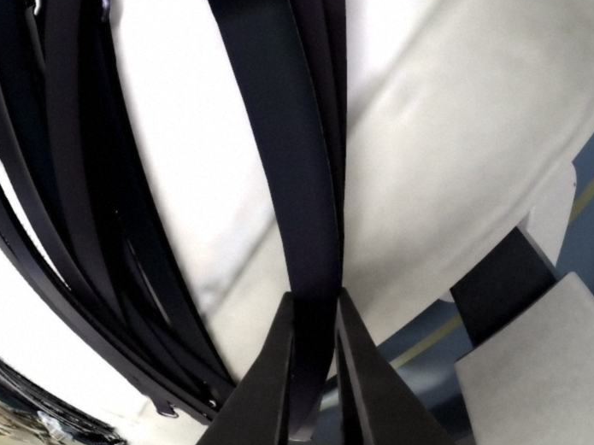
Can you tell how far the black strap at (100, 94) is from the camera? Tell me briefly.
Around 84 millimeters.

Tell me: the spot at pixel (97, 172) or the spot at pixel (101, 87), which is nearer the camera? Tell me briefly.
the spot at pixel (101, 87)

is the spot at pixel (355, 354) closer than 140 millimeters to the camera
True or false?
true

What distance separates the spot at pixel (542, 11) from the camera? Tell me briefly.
Somewhere near 68 millimeters.

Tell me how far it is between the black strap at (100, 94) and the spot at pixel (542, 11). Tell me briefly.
approx 159 millimeters

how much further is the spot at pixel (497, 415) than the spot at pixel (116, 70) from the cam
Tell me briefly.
It's 121 millimeters farther away.

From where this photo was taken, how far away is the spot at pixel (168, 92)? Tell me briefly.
It's roughly 93 millimeters from the lens.

